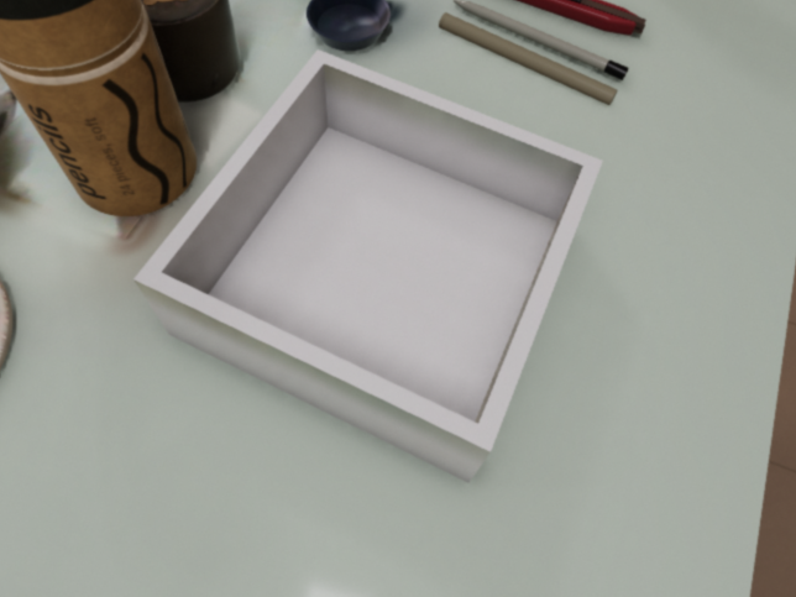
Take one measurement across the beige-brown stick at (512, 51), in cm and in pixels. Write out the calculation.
Physical size ~ 13.0 cm
Edges: (440, 18), (614, 98)
Size in pixels = sqrt((614 - 440)**2 + (98 - 18)**2) = 192 px
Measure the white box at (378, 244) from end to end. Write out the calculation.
Physical size ~ 16.3 cm
Edges: (222, 167), (539, 323)
Size in pixels = sqrt((539 - 222)**2 + (323 - 167)**2) = 353 px
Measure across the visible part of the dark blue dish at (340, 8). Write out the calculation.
Physical size ~ 5.6 cm
Edges: (306, 17), (390, 17)
Size in pixels = 390 - 306 = 84 px
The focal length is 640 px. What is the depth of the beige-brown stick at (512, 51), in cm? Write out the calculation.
Depth = focal length * physical size / size in pixels = 640 * 13.0 / 192 = 43.3 cm
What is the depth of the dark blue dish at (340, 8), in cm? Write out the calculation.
Depth = focal length * physical size / size in pixels = 640 * 5.6 / 84 = 42.7 cm
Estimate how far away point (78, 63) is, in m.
0.27
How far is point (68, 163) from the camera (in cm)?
31.9
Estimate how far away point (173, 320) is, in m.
0.30
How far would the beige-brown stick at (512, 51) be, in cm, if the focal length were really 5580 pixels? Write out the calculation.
Depth = focal length * physical size / size in pixels = 5580 * 13.0 / 192 = 377.8 cm
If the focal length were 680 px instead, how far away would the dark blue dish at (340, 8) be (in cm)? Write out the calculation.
Depth = focal length * physical size / size in pixels = 680 * 5.6 / 84 = 45.3 cm
